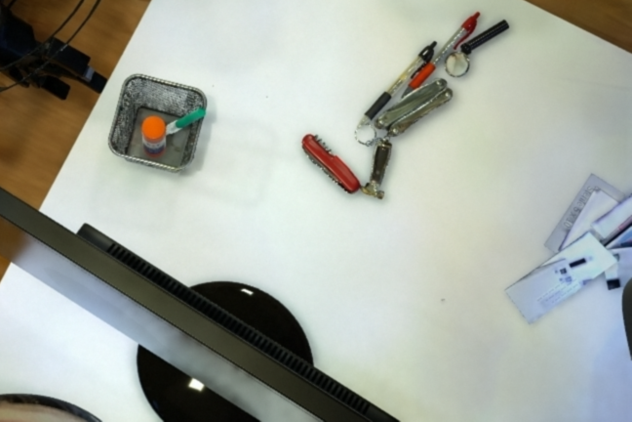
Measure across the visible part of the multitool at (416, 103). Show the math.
True size: about 9.7 cm
Opposite edges: (379, 129), (446, 84)
Size in pixels = sqrt((446 - 379)^2 + (129 - 84)^2) = 81 px
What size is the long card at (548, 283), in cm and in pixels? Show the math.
True size: about 12.6 cm
Opposite edges: (516, 307), (602, 245)
Size in pixels = sqrt((602 - 516)^2 + (307 - 245)^2) = 106 px
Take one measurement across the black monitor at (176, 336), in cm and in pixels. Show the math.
True size: about 15.0 cm
Opposite edges: (150, 405), (197, 284)
Size in pixels = sqrt((197 - 150)^2 + (405 - 284)^2) = 130 px
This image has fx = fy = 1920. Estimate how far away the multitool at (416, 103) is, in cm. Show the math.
Depth = focal length * true size / size in pixels = 1920 * 9.7 / 81 = 229.9 cm
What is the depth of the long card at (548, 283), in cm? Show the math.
Depth = focal length * true size / size in pixels = 1920 * 12.6 / 106 = 228.2 cm
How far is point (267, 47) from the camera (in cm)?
231.3
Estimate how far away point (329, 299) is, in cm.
226.0
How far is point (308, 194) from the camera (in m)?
2.282
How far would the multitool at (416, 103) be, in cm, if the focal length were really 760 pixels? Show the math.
Depth = focal length * true size / size in pixels = 760 * 9.7 / 81 = 91.0 cm
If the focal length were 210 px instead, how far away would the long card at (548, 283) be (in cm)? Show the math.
Depth = focal length * true size / size in pixels = 210 * 12.6 / 106 = 25.0 cm
